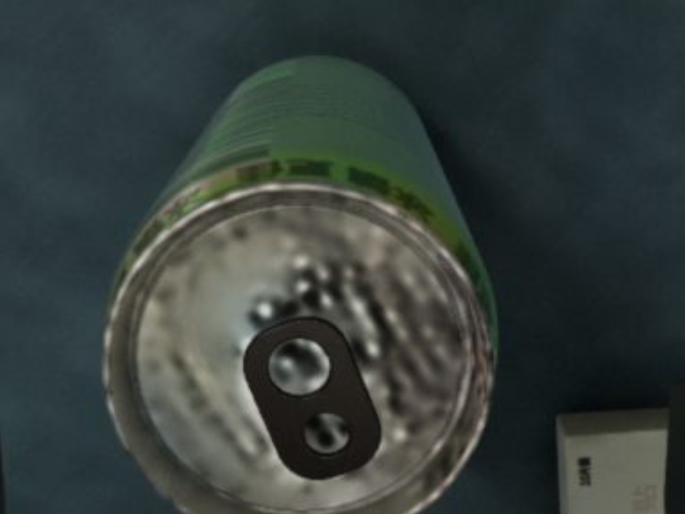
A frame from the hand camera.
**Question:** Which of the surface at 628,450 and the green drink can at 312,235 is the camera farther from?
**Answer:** surface at 628,450

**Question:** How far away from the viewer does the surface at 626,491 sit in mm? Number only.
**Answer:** 306

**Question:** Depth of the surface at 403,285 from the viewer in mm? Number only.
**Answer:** 157

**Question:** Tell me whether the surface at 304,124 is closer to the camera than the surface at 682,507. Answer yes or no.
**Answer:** No

